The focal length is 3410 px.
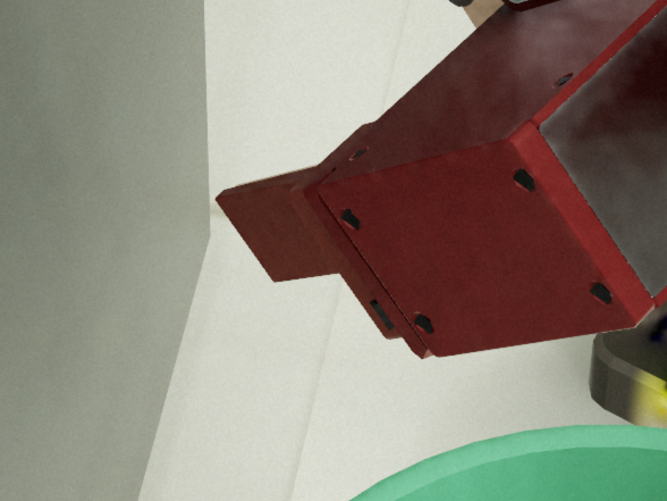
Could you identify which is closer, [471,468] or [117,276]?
[471,468]

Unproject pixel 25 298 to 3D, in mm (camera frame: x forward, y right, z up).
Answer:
(1174, -106, -16)

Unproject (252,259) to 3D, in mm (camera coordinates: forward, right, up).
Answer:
(1651, -39, -4)

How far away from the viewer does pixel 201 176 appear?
152.8 cm

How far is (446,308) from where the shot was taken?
0.657 m

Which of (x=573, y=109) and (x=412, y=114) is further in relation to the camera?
(x=412, y=114)

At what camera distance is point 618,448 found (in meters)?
1.232

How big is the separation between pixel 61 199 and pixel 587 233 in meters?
0.618

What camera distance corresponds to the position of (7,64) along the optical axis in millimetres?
1089

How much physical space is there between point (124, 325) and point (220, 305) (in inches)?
9.91

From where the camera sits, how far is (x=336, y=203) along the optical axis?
0.660m

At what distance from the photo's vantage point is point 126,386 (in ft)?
4.627

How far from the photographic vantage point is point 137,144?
135.1 cm

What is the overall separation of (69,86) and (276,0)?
22.60 inches

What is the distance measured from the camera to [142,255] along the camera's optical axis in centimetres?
140.1

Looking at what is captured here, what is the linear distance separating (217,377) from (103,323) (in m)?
0.274

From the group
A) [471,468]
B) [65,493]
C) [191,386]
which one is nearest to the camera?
[471,468]

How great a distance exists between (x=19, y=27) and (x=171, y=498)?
19.53 inches

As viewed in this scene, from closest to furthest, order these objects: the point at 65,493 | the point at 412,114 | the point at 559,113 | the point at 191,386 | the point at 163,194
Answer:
the point at 559,113 < the point at 412,114 < the point at 65,493 < the point at 163,194 < the point at 191,386

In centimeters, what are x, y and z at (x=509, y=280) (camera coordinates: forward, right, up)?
(63.5, 3.3, -0.5)

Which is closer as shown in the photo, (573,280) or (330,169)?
(573,280)

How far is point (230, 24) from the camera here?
1751mm

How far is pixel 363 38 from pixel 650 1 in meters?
1.121
